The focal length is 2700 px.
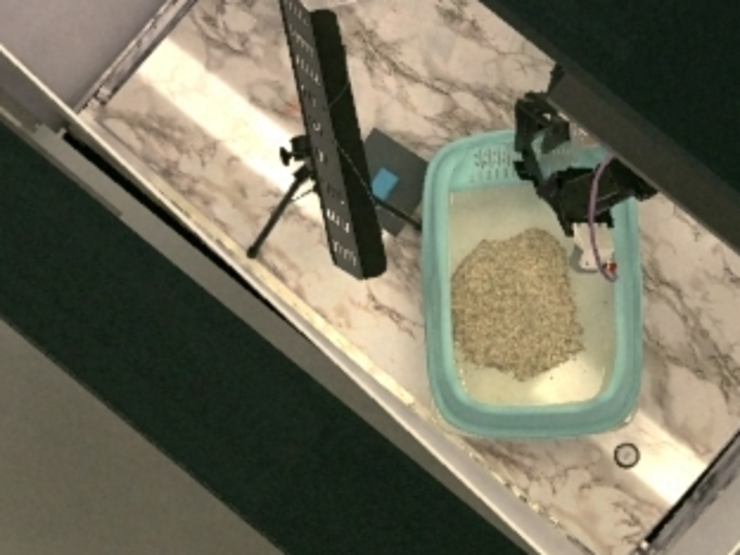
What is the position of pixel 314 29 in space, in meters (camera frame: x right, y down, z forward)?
(-0.080, -0.357, 3.901)

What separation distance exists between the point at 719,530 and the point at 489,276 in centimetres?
74.8

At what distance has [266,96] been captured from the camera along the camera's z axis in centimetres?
433.8

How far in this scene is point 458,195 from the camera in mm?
4298

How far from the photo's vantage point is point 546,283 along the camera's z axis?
4.266 meters

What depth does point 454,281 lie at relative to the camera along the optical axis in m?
4.280

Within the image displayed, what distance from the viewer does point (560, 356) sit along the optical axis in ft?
13.972

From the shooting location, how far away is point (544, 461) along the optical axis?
4251 mm

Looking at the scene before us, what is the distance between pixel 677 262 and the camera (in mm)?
4270

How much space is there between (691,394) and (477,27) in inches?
26.71

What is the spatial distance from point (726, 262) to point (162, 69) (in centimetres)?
95.4

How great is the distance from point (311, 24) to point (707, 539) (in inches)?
36.56

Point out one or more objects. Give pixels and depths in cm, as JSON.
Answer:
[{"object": "black tripod stand", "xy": [337, 126], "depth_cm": 388.4}]

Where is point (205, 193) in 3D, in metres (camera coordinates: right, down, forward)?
(-0.264, -0.135, 4.328)

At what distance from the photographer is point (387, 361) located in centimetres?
428.2
